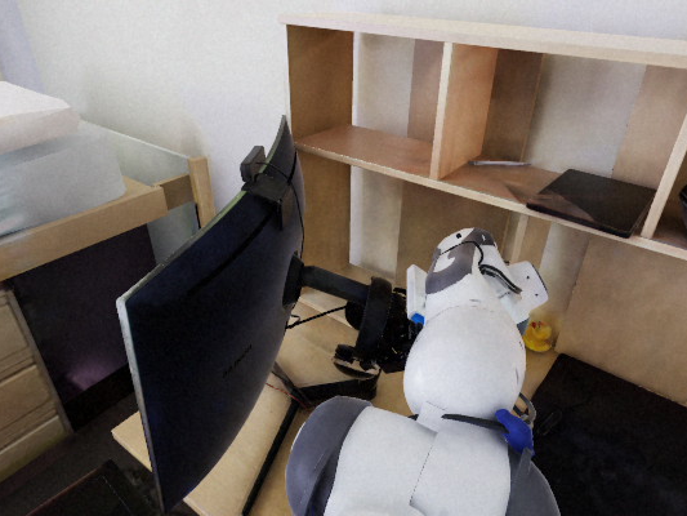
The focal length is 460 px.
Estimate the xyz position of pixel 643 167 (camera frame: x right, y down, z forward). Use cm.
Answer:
(60.1, -18.2, 90.2)

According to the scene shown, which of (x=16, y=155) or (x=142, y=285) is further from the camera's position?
(x=16, y=155)

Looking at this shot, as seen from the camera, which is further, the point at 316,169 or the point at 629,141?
the point at 316,169

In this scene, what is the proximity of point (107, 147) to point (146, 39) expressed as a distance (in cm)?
53.4

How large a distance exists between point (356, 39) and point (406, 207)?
1.522 ft

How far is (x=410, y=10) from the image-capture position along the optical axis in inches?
43.69

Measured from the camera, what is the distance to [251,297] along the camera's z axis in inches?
27.74

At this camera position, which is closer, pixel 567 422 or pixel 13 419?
pixel 567 422

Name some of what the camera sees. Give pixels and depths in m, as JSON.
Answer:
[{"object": "black monitor", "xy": [213, 283], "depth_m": 0.623}, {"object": "headphones", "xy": [371, 319], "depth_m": 0.877}, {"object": "webcam", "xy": [271, 186], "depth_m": 0.792}]

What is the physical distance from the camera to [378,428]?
36.3cm

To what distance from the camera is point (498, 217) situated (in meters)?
1.143

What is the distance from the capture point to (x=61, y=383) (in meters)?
1.990

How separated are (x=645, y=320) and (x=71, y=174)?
161.3 centimetres

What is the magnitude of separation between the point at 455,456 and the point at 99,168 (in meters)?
1.508

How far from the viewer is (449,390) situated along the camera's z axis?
367 millimetres

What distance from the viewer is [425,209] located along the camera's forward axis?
49.85 inches

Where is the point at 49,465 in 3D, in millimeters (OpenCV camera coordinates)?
(-1099, 776, 1801)

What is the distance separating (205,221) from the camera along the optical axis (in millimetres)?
1862
